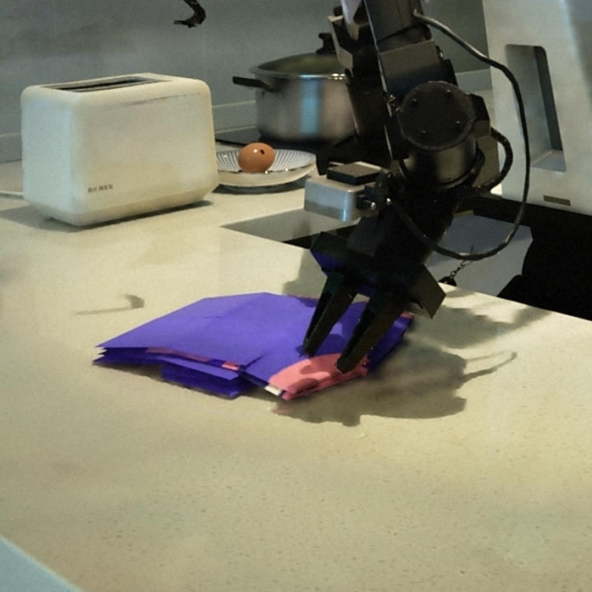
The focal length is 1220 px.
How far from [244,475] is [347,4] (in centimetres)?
46.5

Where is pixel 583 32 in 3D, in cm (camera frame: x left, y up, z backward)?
(-26.0, 23.8, -110.7)

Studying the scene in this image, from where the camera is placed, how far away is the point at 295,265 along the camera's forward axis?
1.303 metres

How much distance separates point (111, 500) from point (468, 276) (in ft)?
3.880

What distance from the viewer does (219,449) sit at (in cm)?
84.3

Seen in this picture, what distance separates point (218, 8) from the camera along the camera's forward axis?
2.171 meters

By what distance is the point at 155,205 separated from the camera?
1.546 m

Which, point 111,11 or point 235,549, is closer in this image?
point 235,549

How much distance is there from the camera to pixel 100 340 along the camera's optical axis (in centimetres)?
107.4

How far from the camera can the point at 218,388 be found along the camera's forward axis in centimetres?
94.2

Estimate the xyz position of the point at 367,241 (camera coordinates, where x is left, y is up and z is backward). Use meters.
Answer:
(-0.055, 0.041, -0.936)

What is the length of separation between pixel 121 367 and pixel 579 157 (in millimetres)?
483

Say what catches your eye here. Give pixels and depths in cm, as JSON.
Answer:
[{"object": "white toaster", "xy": [163, 118], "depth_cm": 151.6}, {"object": "brown egg", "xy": [255, 152], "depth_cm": 172.0}]

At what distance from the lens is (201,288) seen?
122.5cm

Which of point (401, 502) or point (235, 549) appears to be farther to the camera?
point (401, 502)

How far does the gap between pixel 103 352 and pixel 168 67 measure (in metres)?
1.194

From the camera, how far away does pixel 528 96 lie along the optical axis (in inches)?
47.51

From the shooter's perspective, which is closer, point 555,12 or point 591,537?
point 591,537
